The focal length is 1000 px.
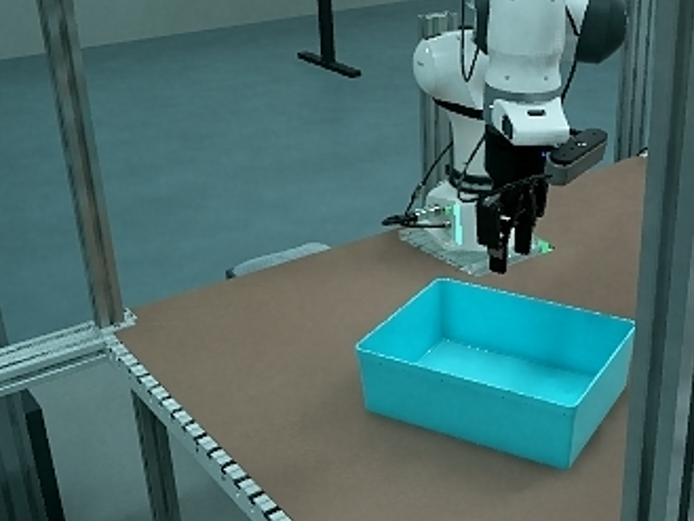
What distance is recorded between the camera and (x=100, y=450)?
2.678 meters

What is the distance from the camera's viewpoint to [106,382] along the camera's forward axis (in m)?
2.982

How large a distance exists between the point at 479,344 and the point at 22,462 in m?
0.973

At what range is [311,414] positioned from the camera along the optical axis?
141.9 centimetres

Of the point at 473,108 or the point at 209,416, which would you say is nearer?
the point at 209,416

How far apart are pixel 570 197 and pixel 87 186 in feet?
3.316

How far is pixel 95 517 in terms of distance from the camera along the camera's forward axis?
7.975 ft

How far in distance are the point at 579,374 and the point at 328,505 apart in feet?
1.466

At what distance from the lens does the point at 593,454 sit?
4.223ft

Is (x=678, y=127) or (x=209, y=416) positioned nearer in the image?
(x=678, y=127)

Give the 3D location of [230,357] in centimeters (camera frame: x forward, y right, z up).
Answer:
(157.7, -17.6, -14.9)

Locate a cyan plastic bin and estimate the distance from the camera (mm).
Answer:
(458, 330), 1560 mm

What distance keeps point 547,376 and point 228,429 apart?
462 millimetres

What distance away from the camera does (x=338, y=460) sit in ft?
4.318

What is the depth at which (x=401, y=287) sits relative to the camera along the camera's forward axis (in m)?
1.761

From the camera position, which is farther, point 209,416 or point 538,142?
point 209,416

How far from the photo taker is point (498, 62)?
1.105 meters

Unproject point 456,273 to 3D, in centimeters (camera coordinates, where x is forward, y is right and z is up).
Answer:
(180.2, 19.8, -2.3)
